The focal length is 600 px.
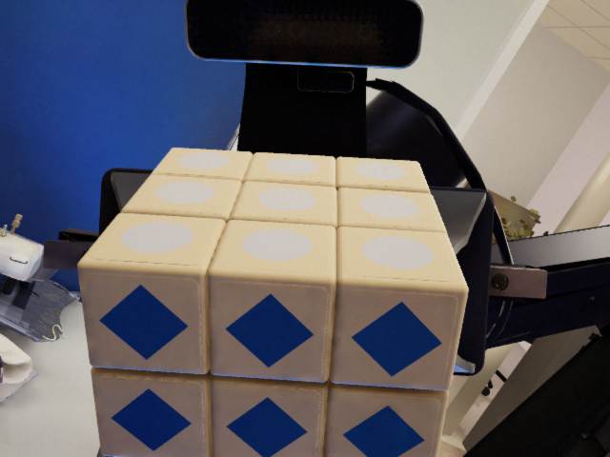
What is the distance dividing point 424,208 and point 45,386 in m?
0.602

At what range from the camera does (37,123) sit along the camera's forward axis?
2.383ft

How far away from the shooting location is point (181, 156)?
5.28 inches

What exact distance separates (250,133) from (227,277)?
144 millimetres

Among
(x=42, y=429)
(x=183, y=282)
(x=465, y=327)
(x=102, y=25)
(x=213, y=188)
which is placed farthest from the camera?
(x=102, y=25)

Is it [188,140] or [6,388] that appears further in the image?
[188,140]

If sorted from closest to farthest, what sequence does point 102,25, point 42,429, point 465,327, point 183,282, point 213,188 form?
point 183,282, point 213,188, point 465,327, point 42,429, point 102,25

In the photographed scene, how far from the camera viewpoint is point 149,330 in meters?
0.093

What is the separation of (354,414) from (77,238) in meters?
0.149

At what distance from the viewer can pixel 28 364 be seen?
575 mm

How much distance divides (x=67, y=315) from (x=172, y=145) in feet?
0.819

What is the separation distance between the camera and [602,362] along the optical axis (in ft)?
1.435

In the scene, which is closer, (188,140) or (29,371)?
(29,371)

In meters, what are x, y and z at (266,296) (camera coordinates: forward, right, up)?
(0.089, -0.006, -0.010)

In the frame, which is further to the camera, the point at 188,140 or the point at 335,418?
the point at 188,140

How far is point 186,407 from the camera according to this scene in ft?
0.324

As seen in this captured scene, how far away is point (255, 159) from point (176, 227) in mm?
39

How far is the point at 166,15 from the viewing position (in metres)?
0.707

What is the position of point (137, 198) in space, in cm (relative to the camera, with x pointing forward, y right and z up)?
(11.1, -3.1, 0.5)

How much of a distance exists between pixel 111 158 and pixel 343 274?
2.328ft

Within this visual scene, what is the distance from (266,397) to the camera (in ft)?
0.319

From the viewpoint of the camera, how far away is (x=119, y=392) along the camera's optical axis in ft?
0.322

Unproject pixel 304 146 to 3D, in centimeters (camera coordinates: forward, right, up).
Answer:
(22.5, 0.0, 3.1)
